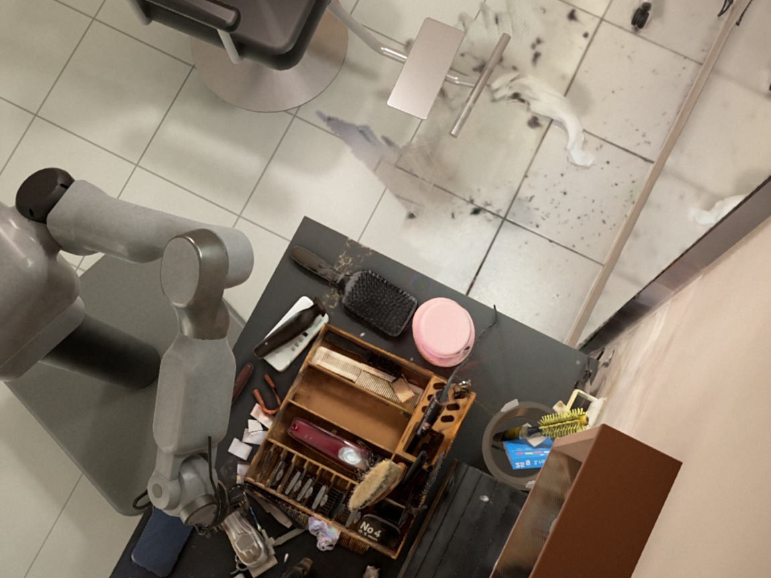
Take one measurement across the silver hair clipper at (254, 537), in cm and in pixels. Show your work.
True size ~ 6.2 cm
Endpoints: (235, 550), (265, 531)
Size in the image = sqrt((265 - 235)**2 + (550 - 531)**2) = 36 px
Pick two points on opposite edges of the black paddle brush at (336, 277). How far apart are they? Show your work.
True size ~ 26.3 cm
Endpoints: (292, 249), (409, 322)
Size in the image = sqrt((409 - 292)**2 + (322 - 249)**2) = 138 px
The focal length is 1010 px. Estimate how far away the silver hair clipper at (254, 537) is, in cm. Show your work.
Depth = focal length * true size / size in the image = 1010 * 6.2 / 36 = 173.9 cm
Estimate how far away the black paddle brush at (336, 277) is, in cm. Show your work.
Depth = focal length * true size / size in the image = 1010 * 26.3 / 138 = 192.5 cm
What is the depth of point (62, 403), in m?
2.632
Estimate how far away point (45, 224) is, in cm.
159.6
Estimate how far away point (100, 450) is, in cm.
261.1
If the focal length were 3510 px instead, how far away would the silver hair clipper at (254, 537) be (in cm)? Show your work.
Depth = focal length * true size / size in the image = 3510 * 6.2 / 36 = 604.5 cm
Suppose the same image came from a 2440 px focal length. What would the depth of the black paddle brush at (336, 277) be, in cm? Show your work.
Depth = focal length * true size / size in the image = 2440 * 26.3 / 138 = 465.0 cm
